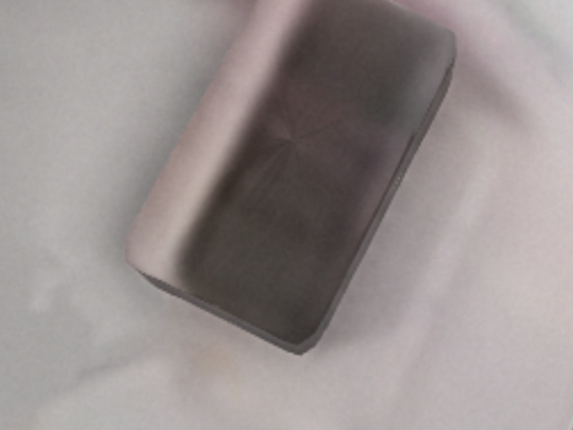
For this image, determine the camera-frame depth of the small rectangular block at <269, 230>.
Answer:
The camera is 35.3 centimeters from the small rectangular block at <269, 230>.
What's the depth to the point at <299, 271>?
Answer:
35.0 centimeters.
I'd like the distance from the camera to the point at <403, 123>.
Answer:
I'd estimate 35.8 centimeters.
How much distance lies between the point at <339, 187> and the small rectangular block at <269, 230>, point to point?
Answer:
Around 2.5 centimeters.
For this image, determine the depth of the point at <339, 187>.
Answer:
35.5 centimeters.
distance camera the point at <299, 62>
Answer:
Looks like 36.4 centimeters.
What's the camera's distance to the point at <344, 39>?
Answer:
About 36.4 centimeters from the camera.
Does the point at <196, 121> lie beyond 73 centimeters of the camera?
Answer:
No.
